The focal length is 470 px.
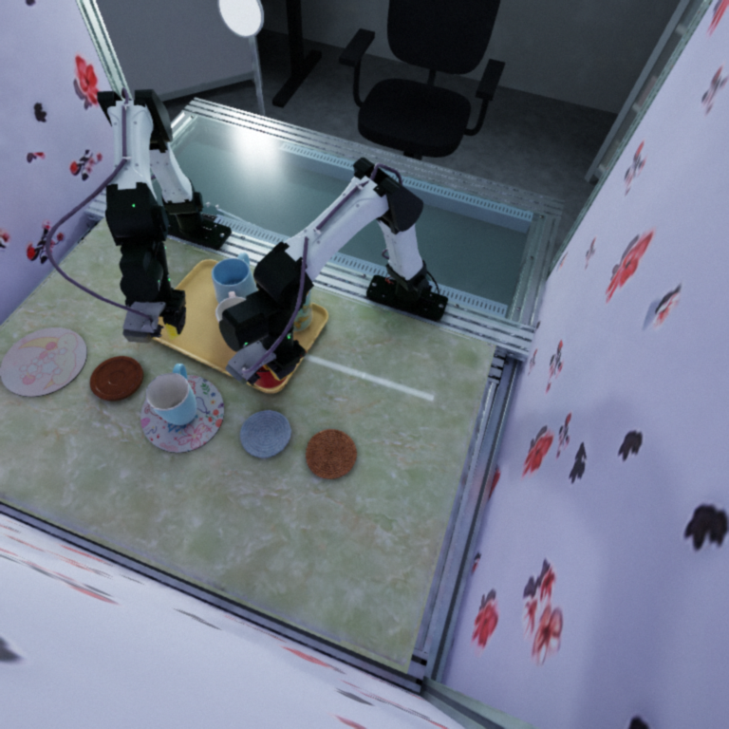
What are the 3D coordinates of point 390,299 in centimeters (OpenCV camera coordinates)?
(6.5, -16.2, 116.4)

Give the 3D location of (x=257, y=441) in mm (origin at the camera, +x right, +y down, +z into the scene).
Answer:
(-223, 161, 974)

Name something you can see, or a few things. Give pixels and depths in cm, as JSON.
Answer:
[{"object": "grey blue coaster", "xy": [263, 432], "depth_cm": 98.5}, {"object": "light blue cup", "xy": [167, 397], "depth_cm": 98.1}, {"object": "white disc", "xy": [233, 18], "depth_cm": 151.8}, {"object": "reddish brown coaster", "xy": [117, 373], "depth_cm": 103.4}, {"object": "white coaster", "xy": [54, 365], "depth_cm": 104.0}]

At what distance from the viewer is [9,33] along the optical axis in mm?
962

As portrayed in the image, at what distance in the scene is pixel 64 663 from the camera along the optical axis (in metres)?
0.137

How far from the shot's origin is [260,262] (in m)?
0.734

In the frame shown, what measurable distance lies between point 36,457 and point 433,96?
2145 millimetres

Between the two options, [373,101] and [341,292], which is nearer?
[341,292]

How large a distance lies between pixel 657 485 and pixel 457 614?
24.23 inches

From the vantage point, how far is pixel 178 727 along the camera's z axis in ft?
0.410

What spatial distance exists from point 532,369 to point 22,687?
3.379 feet

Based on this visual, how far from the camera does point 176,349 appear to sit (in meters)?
1.061

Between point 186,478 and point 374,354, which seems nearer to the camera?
point 186,478

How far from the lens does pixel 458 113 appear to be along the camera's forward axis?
2.128 metres

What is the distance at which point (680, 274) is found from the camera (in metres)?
0.496

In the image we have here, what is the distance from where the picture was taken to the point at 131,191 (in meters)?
0.753

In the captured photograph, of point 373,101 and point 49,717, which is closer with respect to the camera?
point 49,717

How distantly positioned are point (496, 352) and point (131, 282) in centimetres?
81.3
